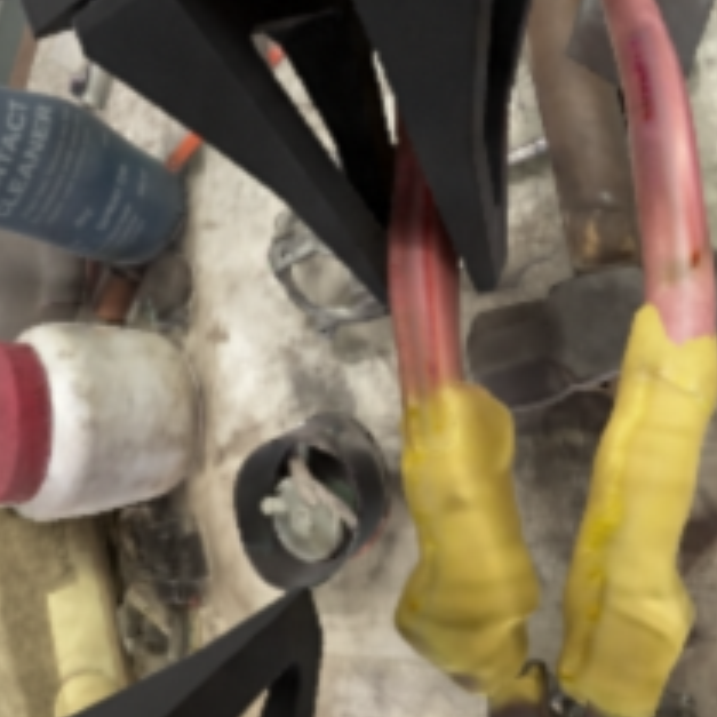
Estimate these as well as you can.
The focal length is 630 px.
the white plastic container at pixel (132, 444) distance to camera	30.8 cm
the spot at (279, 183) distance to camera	10.2 cm
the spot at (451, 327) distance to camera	11.0 cm
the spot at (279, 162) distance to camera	9.8 cm
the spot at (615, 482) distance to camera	10.0 cm
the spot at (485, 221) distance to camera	10.2 cm
